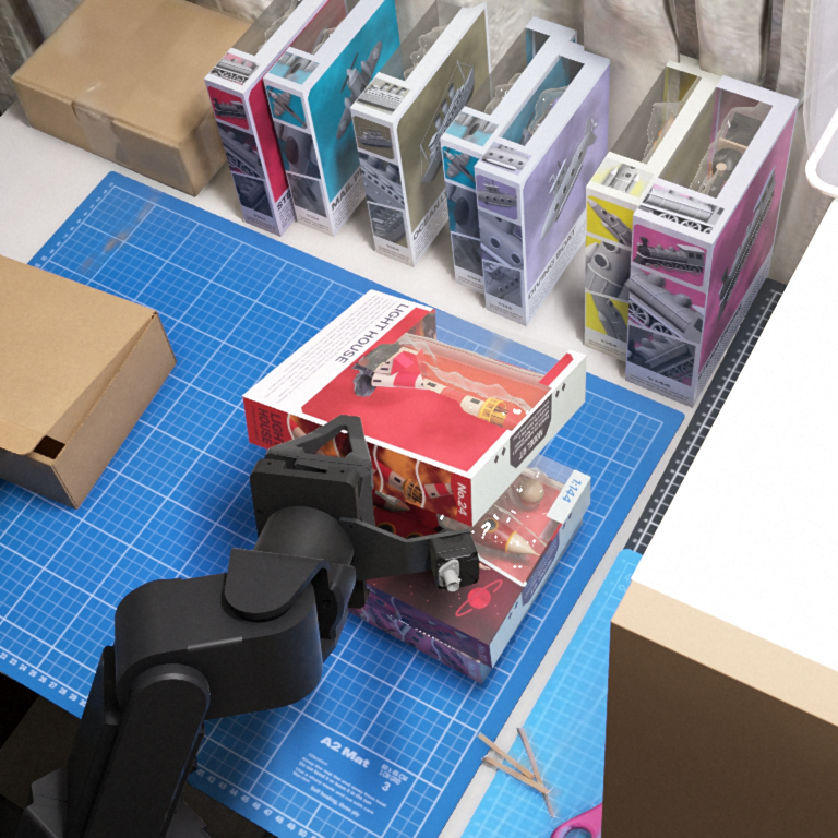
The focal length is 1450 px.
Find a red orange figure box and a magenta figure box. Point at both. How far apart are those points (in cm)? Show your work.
Red orange figure box: at (454, 390), depth: about 96.6 cm
Magenta figure box: at (742, 130), depth: about 106.3 cm
Gap across the image: about 28.7 cm
Depth gap = 106.3 - 96.6 = 9.7 cm
Total distance = sqrt(gap across the image^2 + depth gap^2) = sqrt(28.7^2 + 9.7^2) = 30.3 cm
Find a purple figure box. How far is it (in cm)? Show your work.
Location: (542, 223)
Opposite edges: (500, 315), (572, 41)
Size in pixels = sqrt((572 - 500)^2 + (315 - 41)^2) = 283 px
True size: about 23.3 cm
Depth = focal length * true size / size in pixels = 1450 * 23.3 / 283 = 119.4 cm
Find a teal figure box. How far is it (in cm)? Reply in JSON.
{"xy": [466, 128], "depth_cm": 112.7}
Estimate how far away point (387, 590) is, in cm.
102.8
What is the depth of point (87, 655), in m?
1.107
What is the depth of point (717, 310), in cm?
111.4
